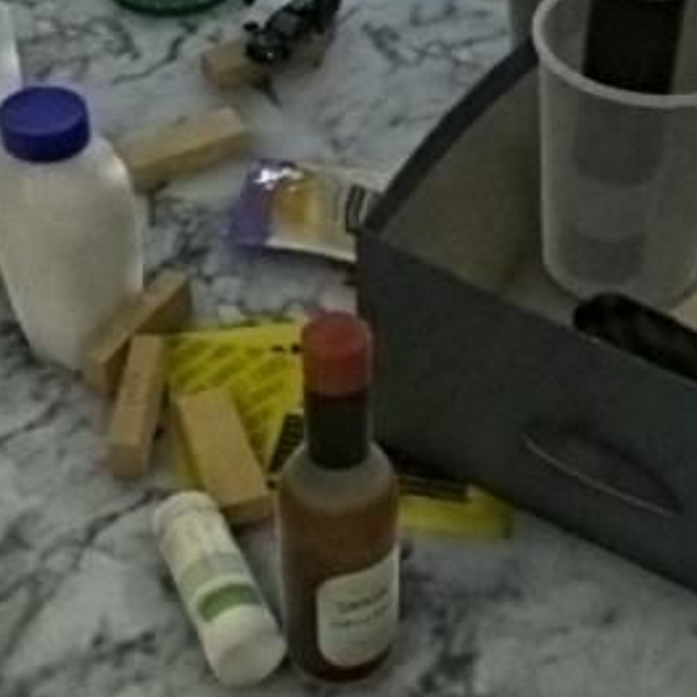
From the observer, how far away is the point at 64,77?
3.213 ft

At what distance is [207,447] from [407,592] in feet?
0.387

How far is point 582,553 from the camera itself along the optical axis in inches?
27.59

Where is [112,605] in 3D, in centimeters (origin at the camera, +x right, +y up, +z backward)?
(-10.3, -11.2, -68.1)

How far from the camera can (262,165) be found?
882 mm

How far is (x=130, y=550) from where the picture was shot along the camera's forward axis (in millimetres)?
704

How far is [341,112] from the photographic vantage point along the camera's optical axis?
3.127 ft

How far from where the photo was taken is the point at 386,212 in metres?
0.701

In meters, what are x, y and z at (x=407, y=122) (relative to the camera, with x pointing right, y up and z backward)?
(0.036, 0.133, -0.945)

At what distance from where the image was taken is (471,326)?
667 mm

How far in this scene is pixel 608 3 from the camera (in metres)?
0.716
